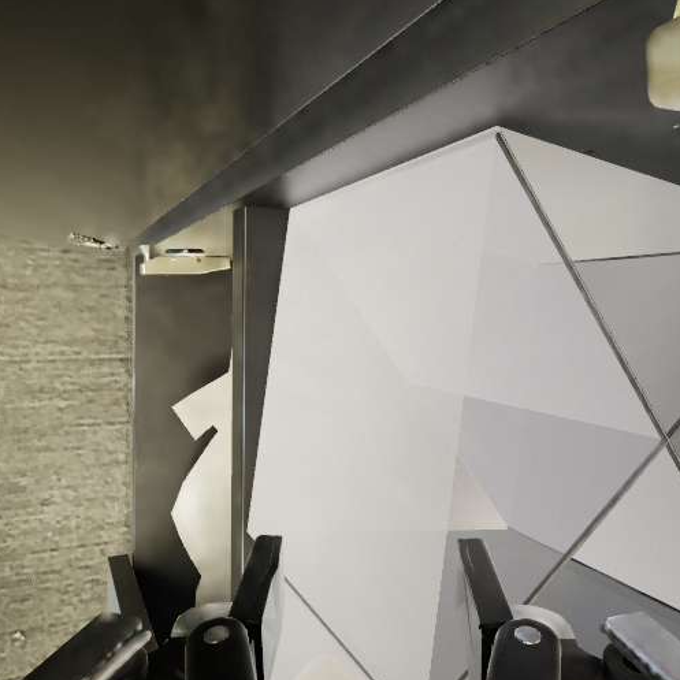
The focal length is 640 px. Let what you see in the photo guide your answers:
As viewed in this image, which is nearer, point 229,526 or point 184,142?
point 184,142

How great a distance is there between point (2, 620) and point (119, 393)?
261 mm

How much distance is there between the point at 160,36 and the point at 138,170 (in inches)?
4.98

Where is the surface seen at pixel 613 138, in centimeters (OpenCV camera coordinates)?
(7.5, -5.5, 17.2)

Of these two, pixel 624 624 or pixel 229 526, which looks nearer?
pixel 624 624

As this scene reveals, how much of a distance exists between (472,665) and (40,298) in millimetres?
665

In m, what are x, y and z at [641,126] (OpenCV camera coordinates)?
(0.077, -0.055, 0.160)

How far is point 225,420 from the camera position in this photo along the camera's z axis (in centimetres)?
60.7

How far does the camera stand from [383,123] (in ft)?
0.54

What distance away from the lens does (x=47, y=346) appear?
702 millimetres

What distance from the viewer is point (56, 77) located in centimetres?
16.1

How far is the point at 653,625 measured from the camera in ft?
0.39

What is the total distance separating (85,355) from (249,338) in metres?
0.48

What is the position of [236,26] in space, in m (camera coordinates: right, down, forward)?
(-0.019, -0.058, 0.118)

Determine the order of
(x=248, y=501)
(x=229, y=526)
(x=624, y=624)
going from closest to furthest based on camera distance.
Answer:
1. (x=624, y=624)
2. (x=248, y=501)
3. (x=229, y=526)

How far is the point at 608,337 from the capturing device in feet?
0.58

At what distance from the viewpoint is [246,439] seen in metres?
0.30

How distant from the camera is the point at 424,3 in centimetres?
9.9

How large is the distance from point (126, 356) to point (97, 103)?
59.0 centimetres

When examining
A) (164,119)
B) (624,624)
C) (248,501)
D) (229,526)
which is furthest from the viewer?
(229,526)

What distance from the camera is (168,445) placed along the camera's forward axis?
646mm

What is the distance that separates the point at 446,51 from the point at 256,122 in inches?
2.25

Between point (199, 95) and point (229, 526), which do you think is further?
point (229, 526)
